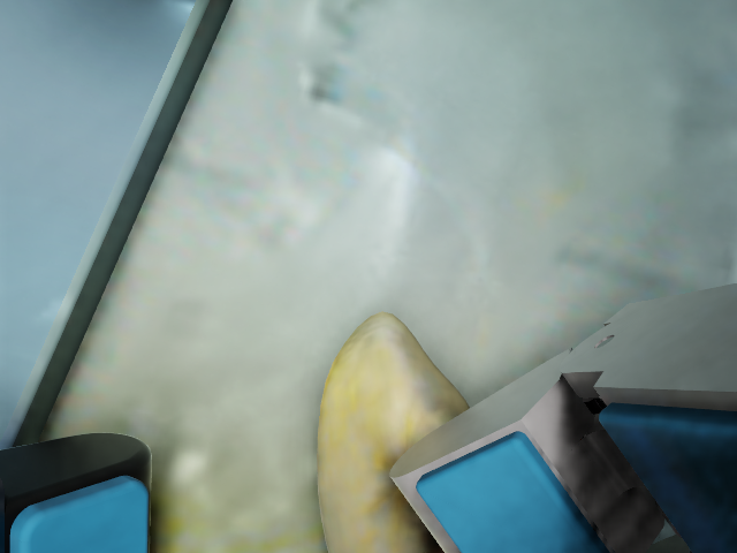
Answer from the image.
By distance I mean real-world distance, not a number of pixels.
How far would I have to move to get from the spot at 294,413 to the spot at 22,348 in a straight line? Tell me briefly. -> It's about 47 millimetres.
Find the distance between the spot at 727,126 and the spot at 233,407. Tell me briefly. -> I'd say 105 millimetres.
Which one is deeper in the image, the spot at 22,348 or the spot at 430,111? Tell me briefly. -> The spot at 430,111, by depth.
Quick one: depth of the spot at 294,413? Tell me briefly. -> Approximately 143 millimetres.
Camera distance of the spot at 351,293? Tell me briefly. -> That's 144 millimetres.
Distance of the spot at 252,116 relative to the spot at 430,111? Tell me briefly. -> The distance is about 32 millimetres.
Checking: how far is the spot at 727,126 from my camera right now? Tell me briefly. -> I'd say 150 millimetres.
